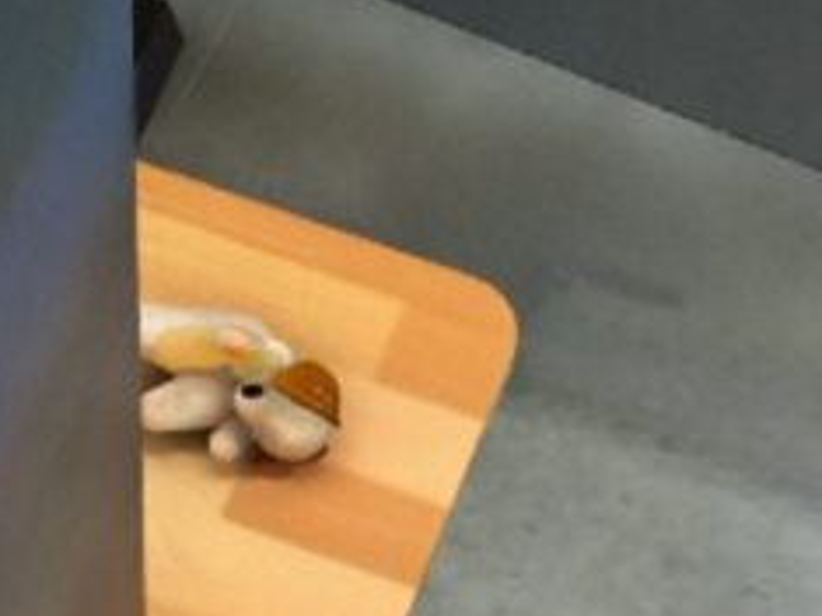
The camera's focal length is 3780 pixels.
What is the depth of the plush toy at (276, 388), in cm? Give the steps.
True size ≈ 5.1 cm
Endpoints: (166, 381), (338, 393)
Size in pixels = √((338 − 166)² + (393 − 381)²) = 172 px
Distance from the camera = focal length × true size ÷ size in pixels = 3780 × 5.1 ÷ 172 = 112.1 cm
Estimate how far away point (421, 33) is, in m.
1.89
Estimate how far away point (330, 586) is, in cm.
110.6
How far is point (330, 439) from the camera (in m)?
1.13
